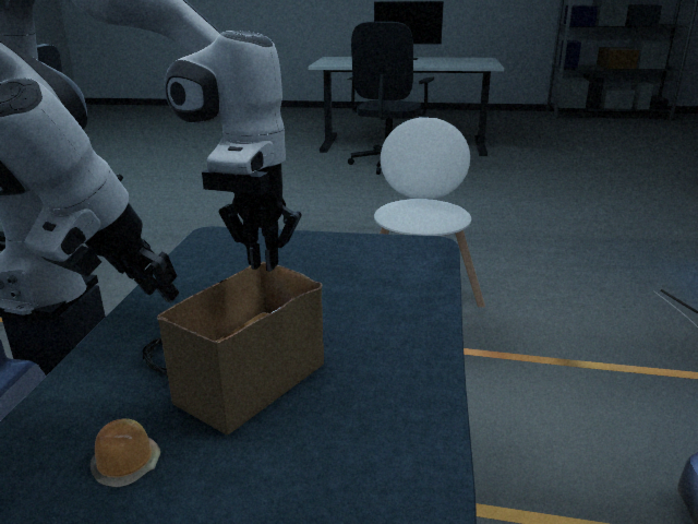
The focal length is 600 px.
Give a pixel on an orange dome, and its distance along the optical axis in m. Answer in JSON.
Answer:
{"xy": [117, 457], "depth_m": 0.796}

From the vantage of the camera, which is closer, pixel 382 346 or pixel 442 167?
pixel 382 346

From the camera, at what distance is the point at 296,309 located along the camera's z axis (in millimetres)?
943

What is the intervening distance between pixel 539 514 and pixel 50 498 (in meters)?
1.349

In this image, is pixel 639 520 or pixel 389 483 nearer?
pixel 389 483

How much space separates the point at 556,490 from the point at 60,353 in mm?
1400

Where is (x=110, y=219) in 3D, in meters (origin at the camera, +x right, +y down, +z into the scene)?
(-0.291, -0.051, 0.731)

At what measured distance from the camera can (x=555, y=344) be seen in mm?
2469

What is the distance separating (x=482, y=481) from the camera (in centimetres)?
179.0

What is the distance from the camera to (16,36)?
40.34 inches

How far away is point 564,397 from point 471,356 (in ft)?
1.279

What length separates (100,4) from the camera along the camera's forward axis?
2.884 ft

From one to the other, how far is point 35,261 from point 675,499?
1790 mm

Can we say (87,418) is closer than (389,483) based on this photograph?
No

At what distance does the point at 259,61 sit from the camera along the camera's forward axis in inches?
31.34

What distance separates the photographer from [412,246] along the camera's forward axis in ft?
4.978

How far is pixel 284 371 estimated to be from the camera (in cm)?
95.6

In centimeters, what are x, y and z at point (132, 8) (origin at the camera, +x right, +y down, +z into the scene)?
(-32.6, -38.2, 90.1)

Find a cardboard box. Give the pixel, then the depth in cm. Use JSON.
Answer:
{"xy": [264, 358], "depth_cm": 90.8}
